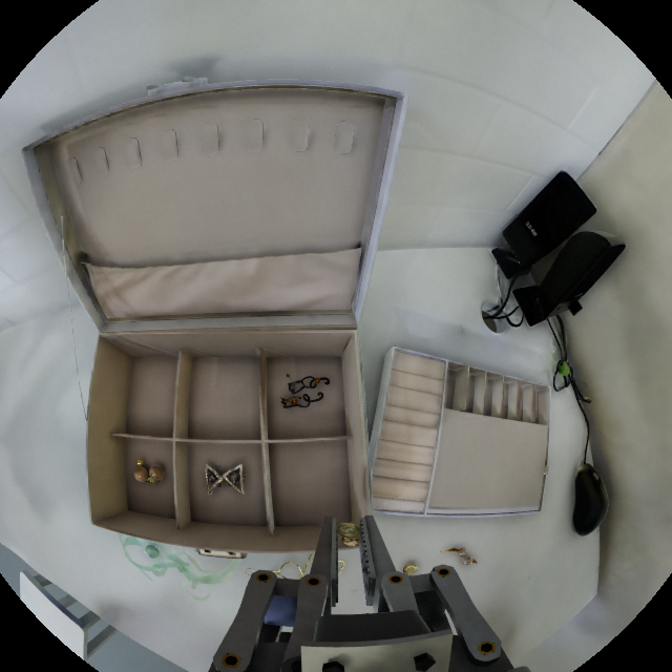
Operator: Which way is the jewelry tray at pixel (x=407, y=433) from the fingertips, left or right, and how far?
a) left 0.057 m
b) right 0.057 m
Robot: b
Operator: Which way is the mint green ribbon necklace at pixel (x=176, y=562), left or right of the gripper jaws?
a) left
b) right
Robot: a
Operator: What horizontal-and-vertical displacement aligns the gripper with the black mouse at pixel (x=589, y=520)?
a) left 0.330 m / down 0.123 m
b) right 0.330 m / up 0.123 m
c) right 0.330 m / down 0.123 m
d) left 0.330 m / up 0.123 m
Robot: c
